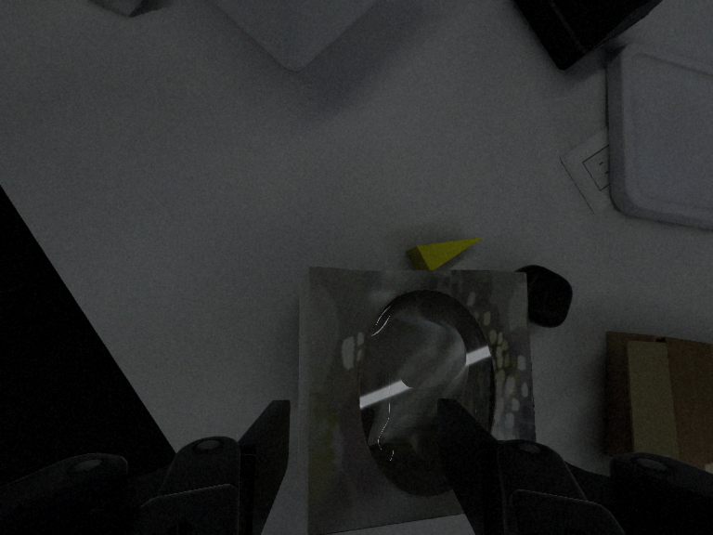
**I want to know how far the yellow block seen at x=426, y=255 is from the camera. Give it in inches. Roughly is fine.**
10 in

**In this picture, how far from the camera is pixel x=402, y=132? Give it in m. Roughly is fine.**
0.30 m

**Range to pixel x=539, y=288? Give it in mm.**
257 mm

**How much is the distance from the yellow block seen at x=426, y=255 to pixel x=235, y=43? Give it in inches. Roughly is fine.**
10 in

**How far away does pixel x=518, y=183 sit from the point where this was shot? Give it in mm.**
322 mm

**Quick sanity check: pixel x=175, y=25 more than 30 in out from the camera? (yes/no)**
no

